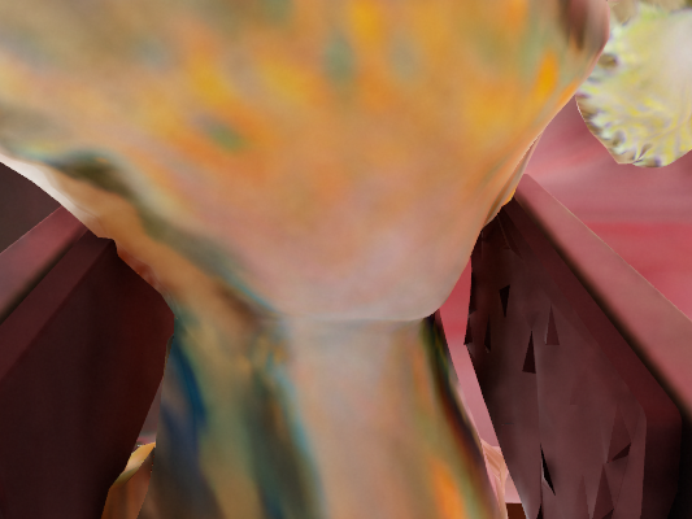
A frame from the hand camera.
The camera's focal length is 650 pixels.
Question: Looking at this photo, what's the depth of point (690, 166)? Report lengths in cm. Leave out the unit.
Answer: 21.2

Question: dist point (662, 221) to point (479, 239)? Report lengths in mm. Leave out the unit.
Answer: 161

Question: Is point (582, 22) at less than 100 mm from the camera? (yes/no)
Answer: yes

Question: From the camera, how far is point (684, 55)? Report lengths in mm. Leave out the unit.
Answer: 179

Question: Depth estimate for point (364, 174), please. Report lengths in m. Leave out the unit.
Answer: 0.050

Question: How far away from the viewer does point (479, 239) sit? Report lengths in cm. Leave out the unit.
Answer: 7.5

